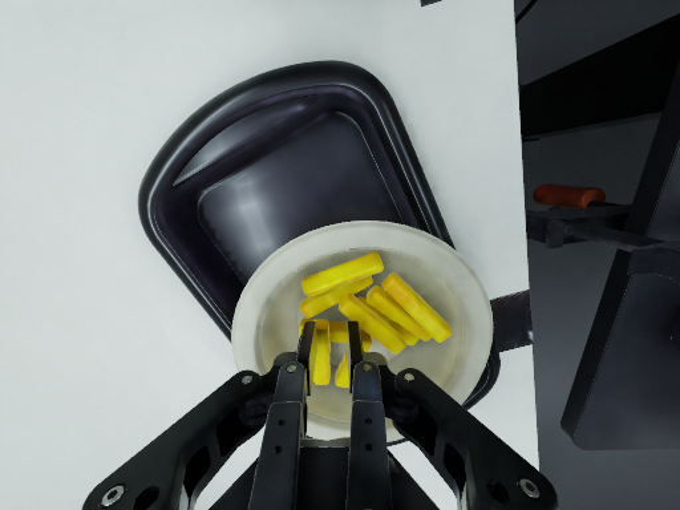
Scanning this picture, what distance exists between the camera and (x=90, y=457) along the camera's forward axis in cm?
23.7

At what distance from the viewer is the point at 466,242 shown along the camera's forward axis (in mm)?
181

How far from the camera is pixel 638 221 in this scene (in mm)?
169

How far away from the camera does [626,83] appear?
24.8 centimetres

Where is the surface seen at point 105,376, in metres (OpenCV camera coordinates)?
(-0.191, 0.099, 0.210)

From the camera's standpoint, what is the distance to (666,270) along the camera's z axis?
138mm

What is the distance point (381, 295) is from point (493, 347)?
8.2 centimetres

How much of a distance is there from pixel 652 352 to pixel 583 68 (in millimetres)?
302

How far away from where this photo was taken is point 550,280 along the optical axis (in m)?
1.049

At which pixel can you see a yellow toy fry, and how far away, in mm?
(316, 300), 173 mm

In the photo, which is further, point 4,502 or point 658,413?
point 4,502

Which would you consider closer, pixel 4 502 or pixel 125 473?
pixel 125 473

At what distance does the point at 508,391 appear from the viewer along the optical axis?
0.221 metres

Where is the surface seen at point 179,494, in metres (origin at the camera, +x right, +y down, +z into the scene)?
(-0.048, 0.073, 0.078)

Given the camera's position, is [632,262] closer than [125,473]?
No

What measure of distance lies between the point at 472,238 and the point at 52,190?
279mm

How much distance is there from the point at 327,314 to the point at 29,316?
22.2cm

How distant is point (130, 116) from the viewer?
0.506 feet
